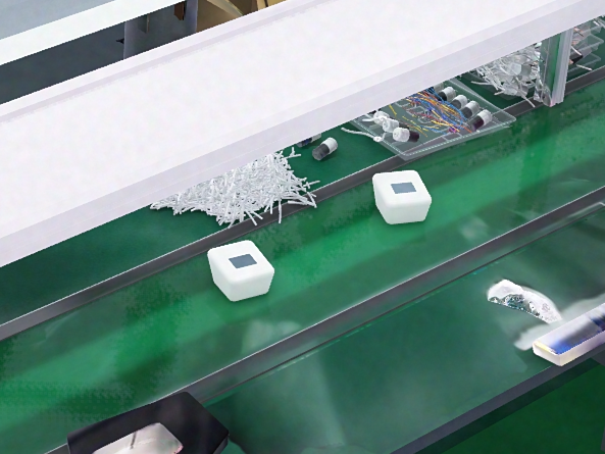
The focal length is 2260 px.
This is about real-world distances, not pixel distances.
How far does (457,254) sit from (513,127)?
1.712 feet

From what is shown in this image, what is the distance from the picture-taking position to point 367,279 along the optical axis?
4.24 metres

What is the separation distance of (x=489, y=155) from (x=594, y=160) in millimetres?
219

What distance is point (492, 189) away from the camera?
14.910 feet

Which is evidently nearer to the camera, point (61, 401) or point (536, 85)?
point (61, 401)

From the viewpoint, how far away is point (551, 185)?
15.011 ft

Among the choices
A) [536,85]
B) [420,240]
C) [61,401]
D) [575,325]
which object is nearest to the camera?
[61,401]

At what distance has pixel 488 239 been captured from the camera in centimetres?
438.8

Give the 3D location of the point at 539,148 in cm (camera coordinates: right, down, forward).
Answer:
(49.1, -16.3, 469.4)

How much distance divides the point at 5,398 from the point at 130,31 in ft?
4.26

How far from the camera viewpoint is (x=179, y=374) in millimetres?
3947

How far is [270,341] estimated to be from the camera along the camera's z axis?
4.05 m

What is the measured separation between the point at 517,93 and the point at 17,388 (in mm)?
1449

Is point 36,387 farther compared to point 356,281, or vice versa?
point 356,281

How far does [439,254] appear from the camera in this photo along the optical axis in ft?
14.21

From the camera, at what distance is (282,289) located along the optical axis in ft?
13.75

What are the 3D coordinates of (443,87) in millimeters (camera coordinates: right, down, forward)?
(301, -299, 4831)
